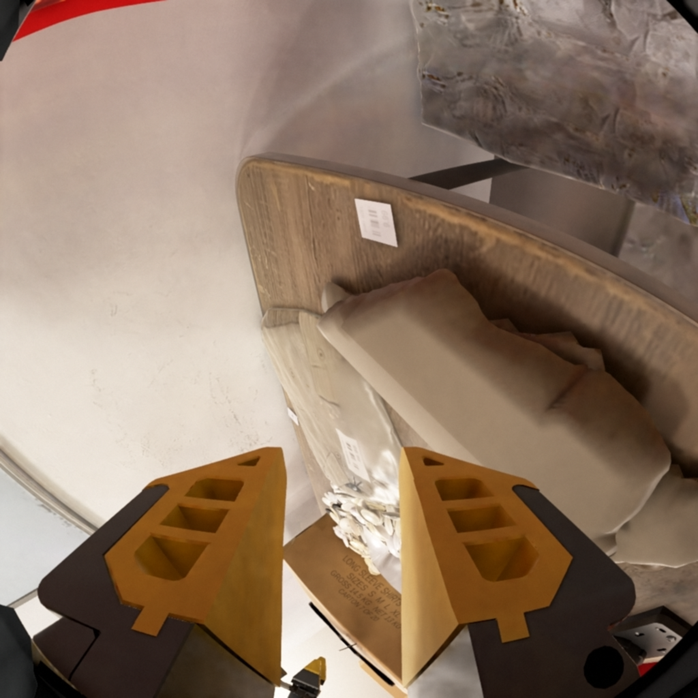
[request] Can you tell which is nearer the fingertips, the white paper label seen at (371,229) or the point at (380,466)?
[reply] The white paper label seen at (371,229).
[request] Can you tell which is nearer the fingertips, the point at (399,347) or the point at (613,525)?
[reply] The point at (399,347).
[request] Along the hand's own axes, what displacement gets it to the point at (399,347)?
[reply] Right by 3.4 cm; down by 3.7 cm; forward by 13.4 cm.
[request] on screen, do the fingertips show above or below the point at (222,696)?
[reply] Above.
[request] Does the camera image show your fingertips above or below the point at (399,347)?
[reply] Below.
